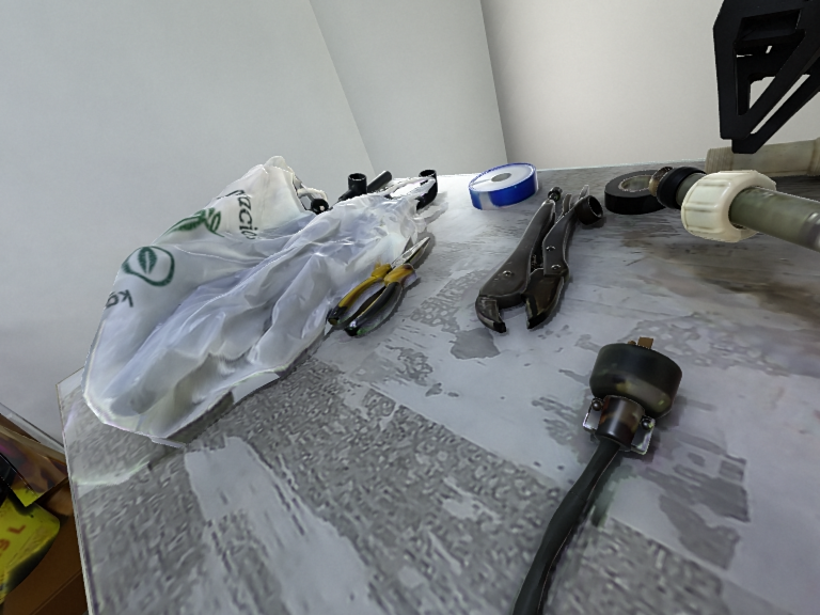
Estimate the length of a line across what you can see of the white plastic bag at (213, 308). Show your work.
True size ≈ 34.5 cm
Endpoints: (84, 401), (382, 189)
Size in the image = sqrt((382 - 84)^2 + (401 - 189)^2) = 366 px
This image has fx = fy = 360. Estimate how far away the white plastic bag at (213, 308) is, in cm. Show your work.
Depth = focal length * true size / size in the image = 360 * 34.5 / 366 = 33.9 cm
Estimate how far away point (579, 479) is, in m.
0.170
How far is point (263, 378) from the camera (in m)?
0.315
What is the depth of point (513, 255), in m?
0.328
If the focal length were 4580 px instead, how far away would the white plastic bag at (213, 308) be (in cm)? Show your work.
Depth = focal length * true size / size in the image = 4580 * 34.5 / 366 = 431.7 cm
